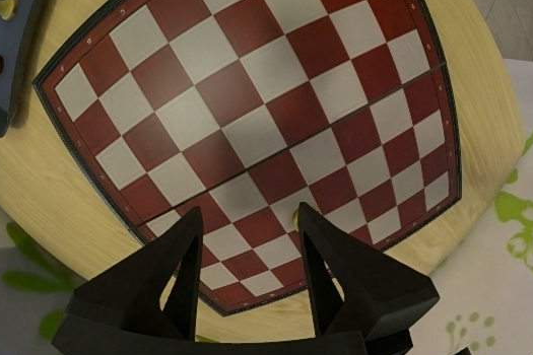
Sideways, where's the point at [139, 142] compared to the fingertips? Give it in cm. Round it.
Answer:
Left: 8 cm.
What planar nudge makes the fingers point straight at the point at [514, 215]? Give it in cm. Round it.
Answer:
Right: 39 cm, then down: 9 cm.
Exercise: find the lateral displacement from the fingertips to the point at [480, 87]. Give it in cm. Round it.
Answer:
Right: 27 cm.
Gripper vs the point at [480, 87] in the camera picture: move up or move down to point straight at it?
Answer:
Up.
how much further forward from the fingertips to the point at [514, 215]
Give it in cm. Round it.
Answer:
Approx. 3 cm.
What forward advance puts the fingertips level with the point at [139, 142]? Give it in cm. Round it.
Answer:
Approx. 6 cm.
